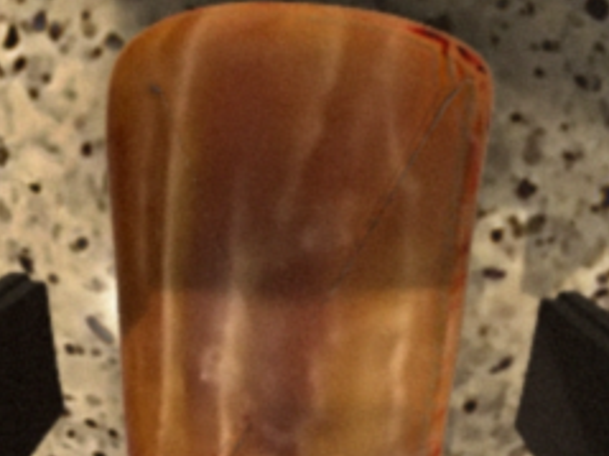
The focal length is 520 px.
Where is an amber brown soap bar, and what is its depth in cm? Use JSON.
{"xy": [263, 177], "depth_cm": 7.2}
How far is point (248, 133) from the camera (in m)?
0.071
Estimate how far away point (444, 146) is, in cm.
7.4
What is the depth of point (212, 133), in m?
0.071
